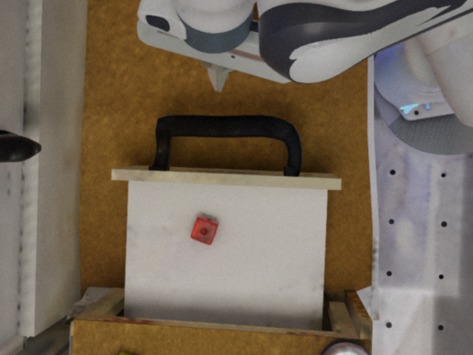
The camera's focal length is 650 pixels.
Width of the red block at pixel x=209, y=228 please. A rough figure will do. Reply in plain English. I'd say 3 cm.
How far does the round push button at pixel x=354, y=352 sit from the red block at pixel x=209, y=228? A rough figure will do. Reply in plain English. Estimated: 27 cm.
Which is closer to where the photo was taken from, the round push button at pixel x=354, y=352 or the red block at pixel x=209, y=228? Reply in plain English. The round push button is the nearer one.
